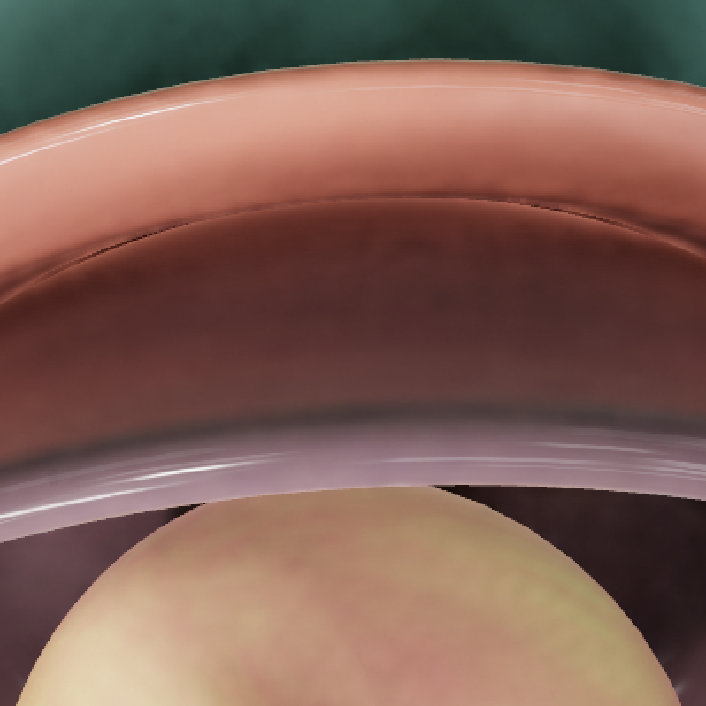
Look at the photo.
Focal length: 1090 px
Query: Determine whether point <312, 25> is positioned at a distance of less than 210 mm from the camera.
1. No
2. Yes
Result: 2
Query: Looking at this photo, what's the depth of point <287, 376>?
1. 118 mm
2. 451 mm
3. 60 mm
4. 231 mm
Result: 3
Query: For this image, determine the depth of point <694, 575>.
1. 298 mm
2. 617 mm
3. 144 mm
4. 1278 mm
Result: 3
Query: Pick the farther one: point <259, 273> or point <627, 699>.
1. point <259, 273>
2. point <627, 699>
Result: 2
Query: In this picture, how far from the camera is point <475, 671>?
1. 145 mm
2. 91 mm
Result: 2
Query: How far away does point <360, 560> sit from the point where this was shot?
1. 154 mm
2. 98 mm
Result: 2
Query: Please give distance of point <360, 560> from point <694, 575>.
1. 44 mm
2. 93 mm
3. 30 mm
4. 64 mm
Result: 4
